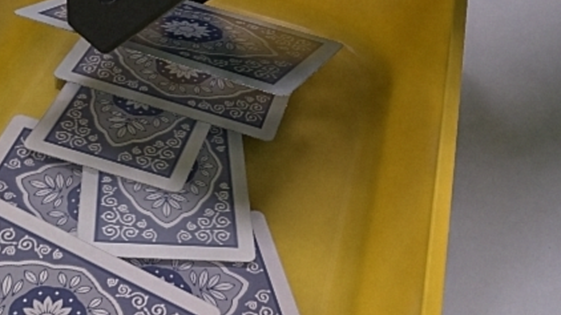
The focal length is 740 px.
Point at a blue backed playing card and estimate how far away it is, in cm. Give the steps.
Pixel: (138, 230)
Opposite edges: (79, 193), (248, 193)
Apparent size = 248 - 79 = 169 px
Actual size: about 5.8 cm
Distance = focal length * actual size / apparent size = 740 * 5.8 / 169 = 25.4 cm
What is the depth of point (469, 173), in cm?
29.4
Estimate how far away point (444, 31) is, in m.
0.253
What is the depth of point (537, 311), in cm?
25.7
